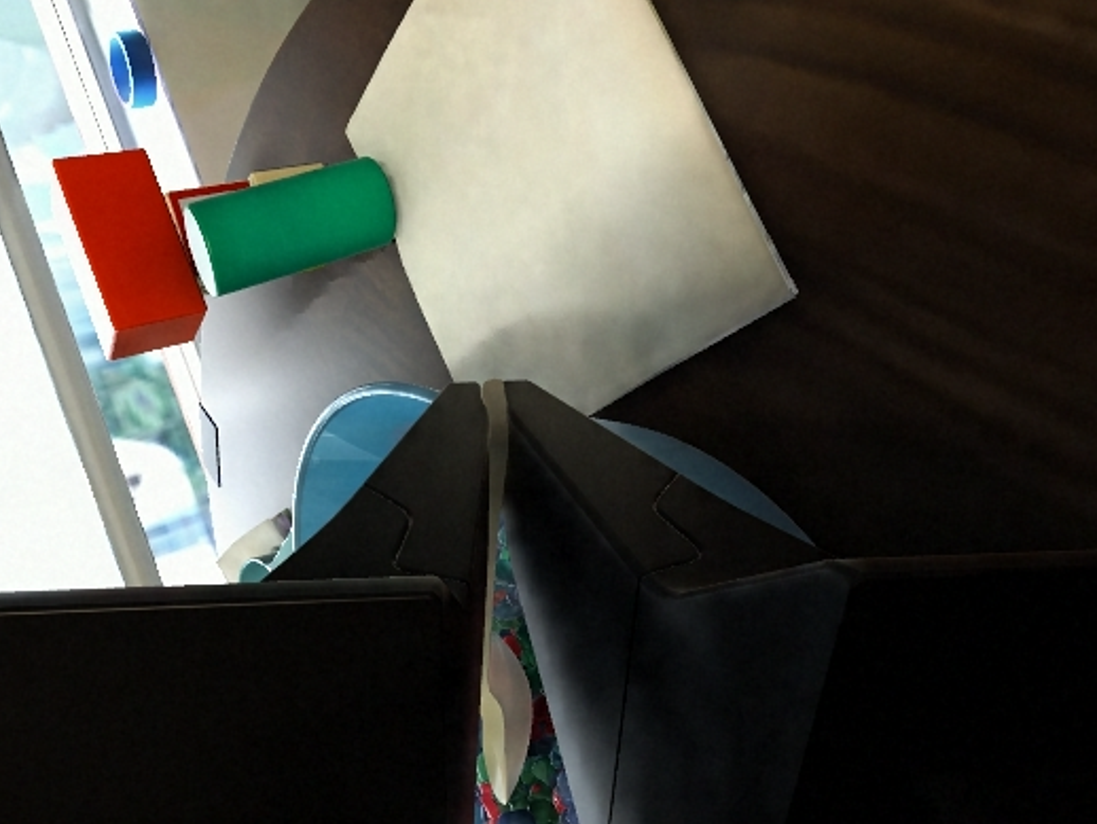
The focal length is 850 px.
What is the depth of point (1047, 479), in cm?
13.5
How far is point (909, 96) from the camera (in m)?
0.136
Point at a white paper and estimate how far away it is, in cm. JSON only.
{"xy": [594, 183], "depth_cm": 19.4}
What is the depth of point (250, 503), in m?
0.498
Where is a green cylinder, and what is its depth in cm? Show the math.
Location: (242, 240)
Endpoints: (192, 253), (391, 192)
Size in pixels = √((391 - 192)² + (253 - 192)²) = 208 px
Real size ≈ 6.4 cm
Distance = focal length × real size / size in pixels = 850 × 6.4 / 208 = 26.2 cm
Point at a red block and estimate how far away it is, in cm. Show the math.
Location: (140, 276)
Endpoints: (91, 154), (162, 349)
Size in pixels = √((162 - 91)² + (349 - 154)²) = 208 px
Real size ≈ 6.5 cm
Distance = focal length × real size / size in pixels = 850 × 6.5 / 208 = 26.6 cm
